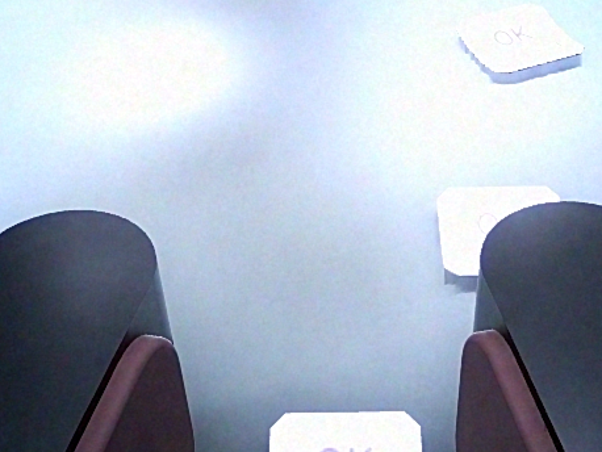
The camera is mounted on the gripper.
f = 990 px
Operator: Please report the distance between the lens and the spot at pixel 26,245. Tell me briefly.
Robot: Roughly 110 millimeters from the viewpoint.
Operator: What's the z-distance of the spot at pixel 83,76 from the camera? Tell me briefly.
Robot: 205 millimeters, roughly.
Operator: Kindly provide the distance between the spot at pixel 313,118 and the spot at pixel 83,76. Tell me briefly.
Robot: Straight line: 50 millimeters.
